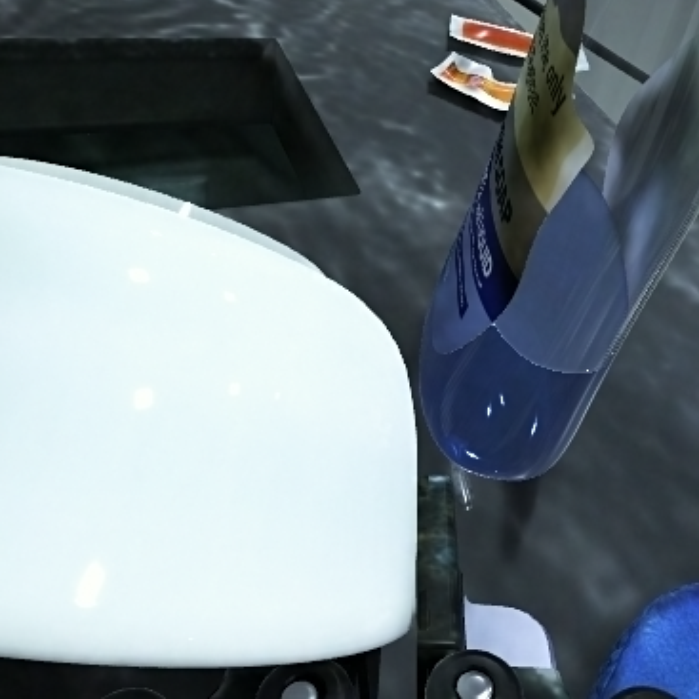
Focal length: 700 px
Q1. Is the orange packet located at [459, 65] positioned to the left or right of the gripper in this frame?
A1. right

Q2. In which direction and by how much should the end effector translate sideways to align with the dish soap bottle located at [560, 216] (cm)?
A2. right by 3.5

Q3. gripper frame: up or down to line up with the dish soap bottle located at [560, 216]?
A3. up

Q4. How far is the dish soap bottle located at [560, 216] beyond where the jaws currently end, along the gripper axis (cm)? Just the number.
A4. 5.2

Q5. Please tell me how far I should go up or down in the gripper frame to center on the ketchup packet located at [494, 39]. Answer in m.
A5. up by 0.039

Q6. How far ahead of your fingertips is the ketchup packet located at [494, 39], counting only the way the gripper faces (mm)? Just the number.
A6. 386

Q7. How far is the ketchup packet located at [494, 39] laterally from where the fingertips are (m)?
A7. right by 0.051

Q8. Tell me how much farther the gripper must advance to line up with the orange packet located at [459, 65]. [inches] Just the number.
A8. 13.2

